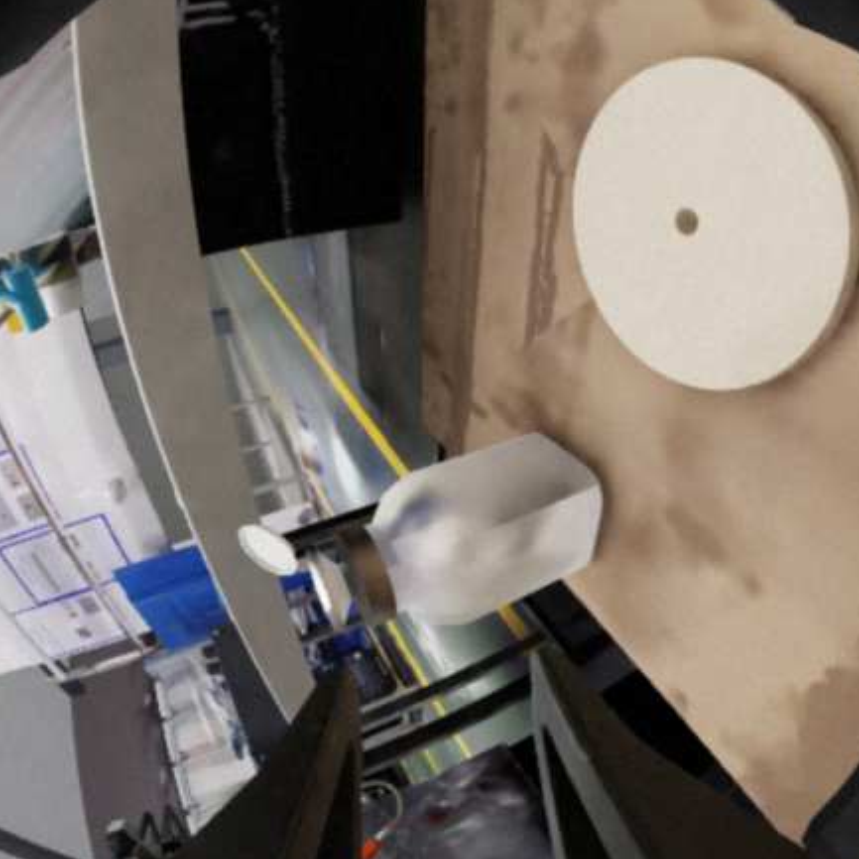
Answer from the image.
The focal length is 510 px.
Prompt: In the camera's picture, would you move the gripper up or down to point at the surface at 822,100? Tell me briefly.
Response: Up, in the camera frame.

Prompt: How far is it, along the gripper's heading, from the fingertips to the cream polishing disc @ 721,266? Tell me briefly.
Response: 0.058 metres from the fingertips.

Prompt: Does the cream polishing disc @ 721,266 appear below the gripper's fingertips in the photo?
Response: No.

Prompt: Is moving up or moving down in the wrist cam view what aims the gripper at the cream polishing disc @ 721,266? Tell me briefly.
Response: That's a move up.

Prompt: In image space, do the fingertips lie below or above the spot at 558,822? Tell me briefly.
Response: The fingertips appear above the spot at 558,822 in the shot.

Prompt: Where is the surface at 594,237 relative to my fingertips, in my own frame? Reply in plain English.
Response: 0.058 metres right, 0.079 metres up and 0.105 metres forward in the gripper frame.

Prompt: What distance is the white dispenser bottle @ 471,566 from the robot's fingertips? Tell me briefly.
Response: Approximately 0.086 metres.

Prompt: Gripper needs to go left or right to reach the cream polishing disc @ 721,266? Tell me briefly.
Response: Pretty sure it's right.

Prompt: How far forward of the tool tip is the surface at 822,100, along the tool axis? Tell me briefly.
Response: Approximately 0.040 metres.

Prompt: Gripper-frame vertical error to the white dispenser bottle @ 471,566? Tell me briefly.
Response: It's 0.035 metres down in the gripper's frame.

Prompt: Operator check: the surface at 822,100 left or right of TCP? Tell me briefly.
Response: Confirmed: right.

